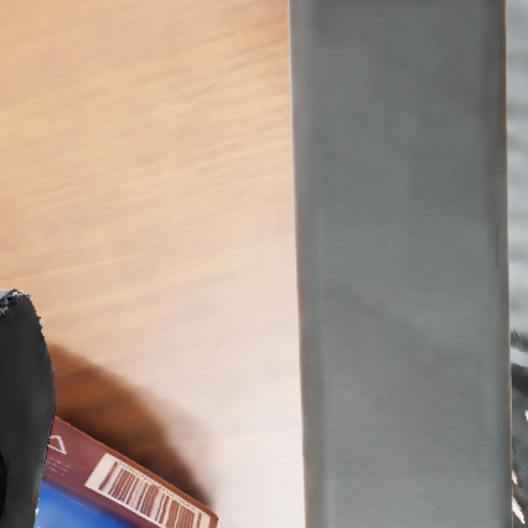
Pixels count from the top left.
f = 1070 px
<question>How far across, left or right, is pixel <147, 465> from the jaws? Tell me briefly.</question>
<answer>About 0.091 m left, I think.</answer>
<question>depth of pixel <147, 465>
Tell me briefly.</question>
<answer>Around 0.382 m.</answer>
